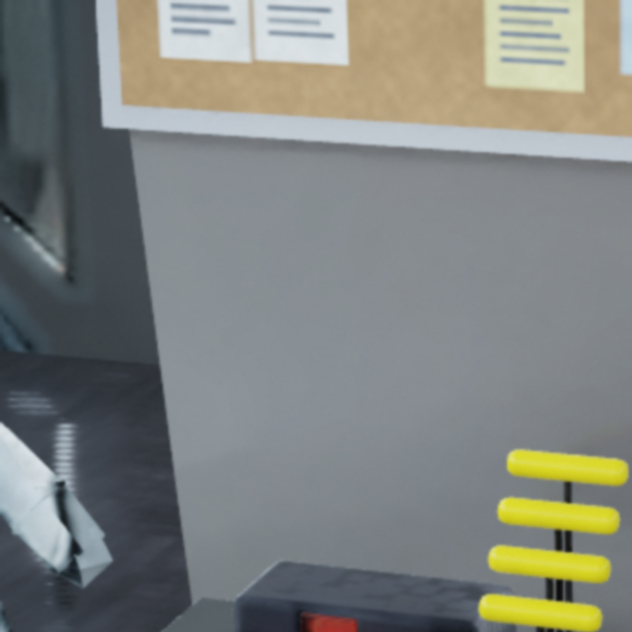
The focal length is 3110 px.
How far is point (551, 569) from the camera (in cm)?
229.5
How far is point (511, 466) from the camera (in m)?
2.334
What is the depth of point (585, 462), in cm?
231.6
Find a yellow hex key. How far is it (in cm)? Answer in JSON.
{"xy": [524, 468], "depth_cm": 233.0}
